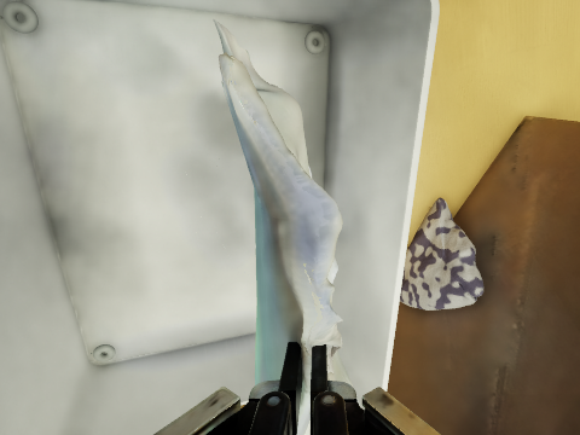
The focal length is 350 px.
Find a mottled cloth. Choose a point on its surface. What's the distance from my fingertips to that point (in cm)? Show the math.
Where the fingertips would meet: at (307, 359), depth ≈ 17.6 cm
Mottled cloth: at (440, 265), depth ≈ 43.6 cm
Ahead = object depth − fingertip depth = 43.6 − 17.6 = 26.0 cm
Right of the fingertips ≈ 15.4 cm
Down from the fingertips ≈ -1.2 cm
Straight-line distance = √(ahead² + right² + down²) = √(26.0² + 15.4² + (-1.2)²) = 30.2 cm
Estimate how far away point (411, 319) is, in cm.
47.5
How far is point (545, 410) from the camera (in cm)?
31.2
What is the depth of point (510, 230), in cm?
41.9
